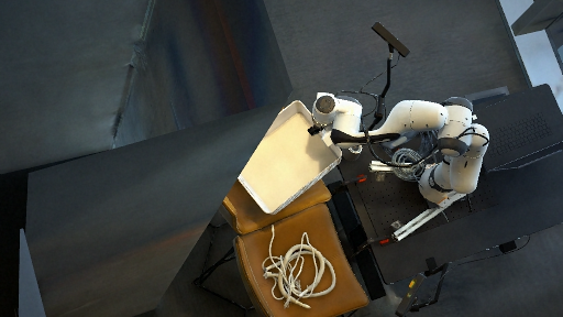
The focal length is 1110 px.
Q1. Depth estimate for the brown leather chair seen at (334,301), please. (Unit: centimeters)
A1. Approximately 441 centimetres

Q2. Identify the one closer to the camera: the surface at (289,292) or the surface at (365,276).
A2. The surface at (289,292)

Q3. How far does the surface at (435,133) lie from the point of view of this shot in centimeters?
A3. Approximately 472 centimetres

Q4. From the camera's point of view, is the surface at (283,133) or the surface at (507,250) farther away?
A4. The surface at (507,250)

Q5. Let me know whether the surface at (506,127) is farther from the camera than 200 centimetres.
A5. Yes

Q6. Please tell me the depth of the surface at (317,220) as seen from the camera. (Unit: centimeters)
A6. Approximately 449 centimetres

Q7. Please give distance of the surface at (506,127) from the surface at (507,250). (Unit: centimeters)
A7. Approximately 88 centimetres

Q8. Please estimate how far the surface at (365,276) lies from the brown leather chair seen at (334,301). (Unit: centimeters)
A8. Approximately 75 centimetres

